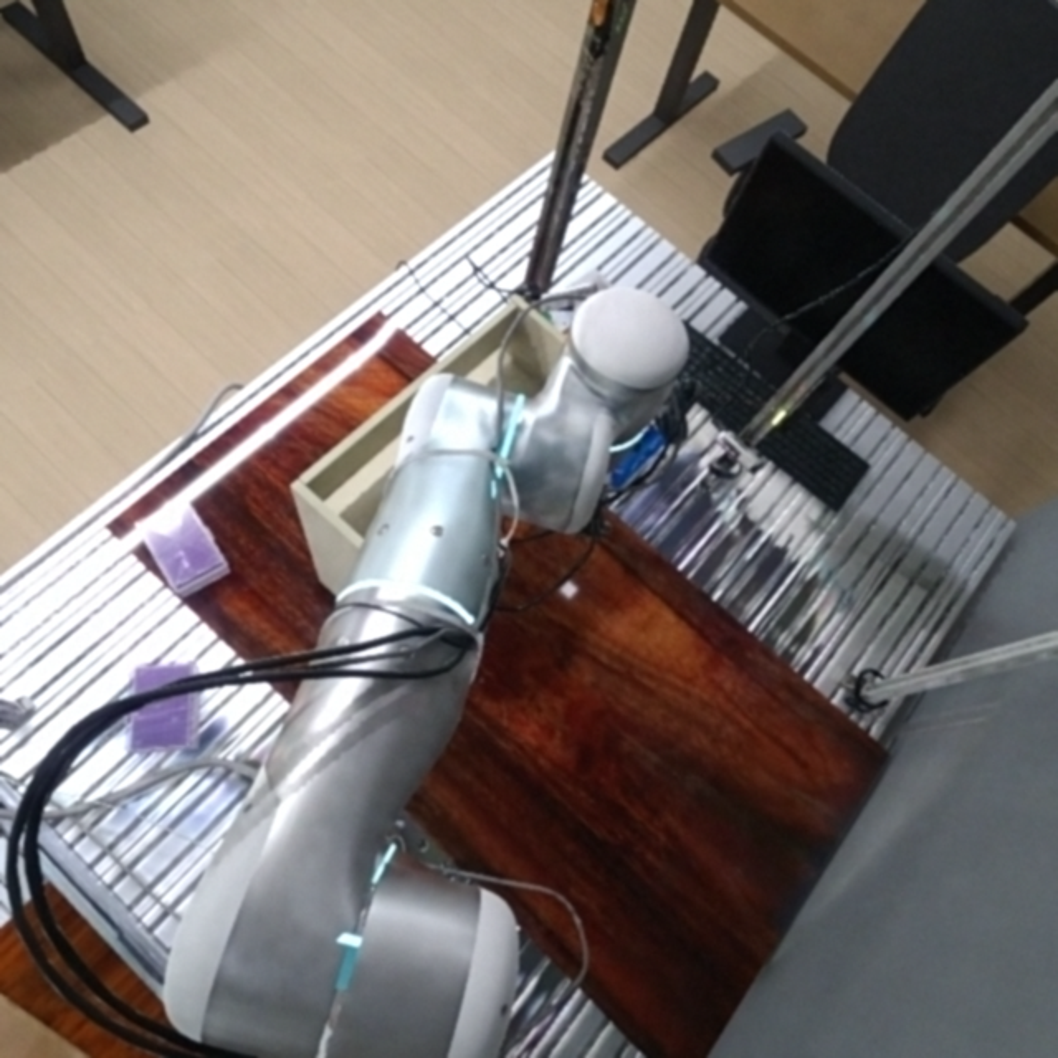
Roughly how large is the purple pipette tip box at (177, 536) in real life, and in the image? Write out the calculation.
Actual size: about 13.4 cm
Endpoints: (161, 509), (205, 585)
Size in pixels = sqrt((205 - 161)^2 + (585 - 509)^2) = 88 px
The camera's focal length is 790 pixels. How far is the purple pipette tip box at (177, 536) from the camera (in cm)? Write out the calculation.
Depth = focal length * actual size / size in pixels = 790 * 13.4 / 88 = 120.3 cm
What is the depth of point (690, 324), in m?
1.561
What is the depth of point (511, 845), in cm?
119.1
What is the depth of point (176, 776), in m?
1.153
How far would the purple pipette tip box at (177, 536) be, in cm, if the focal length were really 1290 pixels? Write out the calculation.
Depth = focal length * actual size / size in pixels = 1290 * 13.4 / 88 = 196.4 cm
